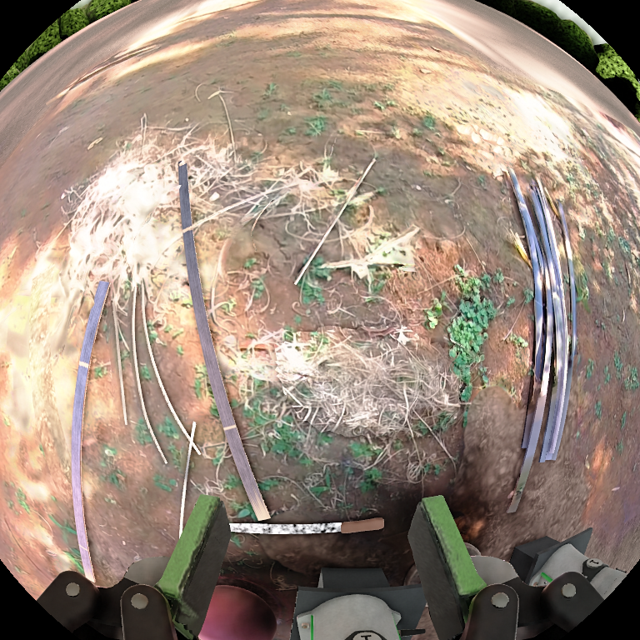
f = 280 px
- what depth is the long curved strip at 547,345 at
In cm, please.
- The z-distance from the camera to the long curved strip at 547,345 is 52.7 centimetres.
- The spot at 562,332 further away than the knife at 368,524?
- Yes
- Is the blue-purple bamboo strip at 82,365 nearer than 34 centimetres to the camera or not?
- No
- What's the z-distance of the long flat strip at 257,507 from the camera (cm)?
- Along the camera's viewing axis, the long flat strip at 257,507 is 44.4 centimetres out.
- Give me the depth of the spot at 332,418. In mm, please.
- The range from the camera to the spot at 332,418 is 490 millimetres.
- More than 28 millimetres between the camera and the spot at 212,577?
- Yes
